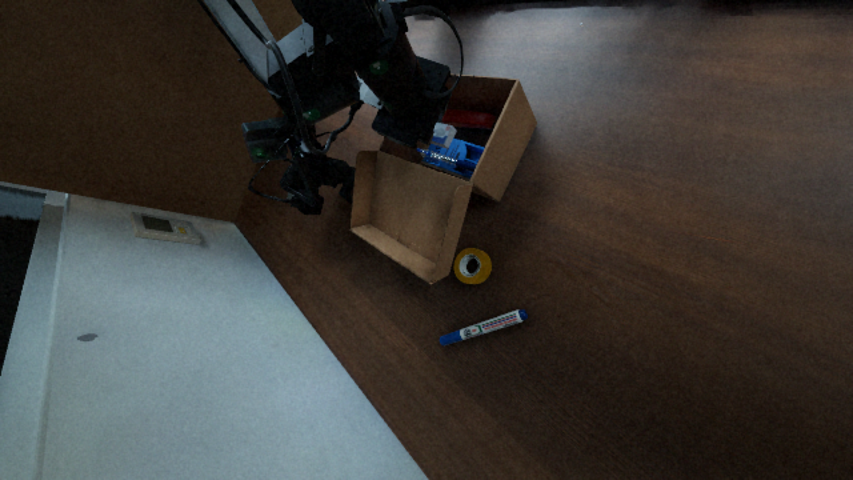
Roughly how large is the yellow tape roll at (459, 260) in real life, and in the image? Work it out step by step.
True size ≈ 5.7 cm
Opposite edges: (454, 266), (491, 266)
Size in pixels = 491 − 454 = 37 px
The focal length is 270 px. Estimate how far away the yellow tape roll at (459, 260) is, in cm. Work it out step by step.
Distance = focal length × true size ÷ size in pixels = 270 × 5.7 ÷ 37 = 41.6 cm
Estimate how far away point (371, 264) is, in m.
0.56
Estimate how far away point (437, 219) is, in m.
0.39
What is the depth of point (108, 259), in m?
0.52
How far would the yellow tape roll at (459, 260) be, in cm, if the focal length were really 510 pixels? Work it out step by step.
Distance = focal length × true size ÷ size in pixels = 510 × 5.7 ÷ 37 = 78.6 cm
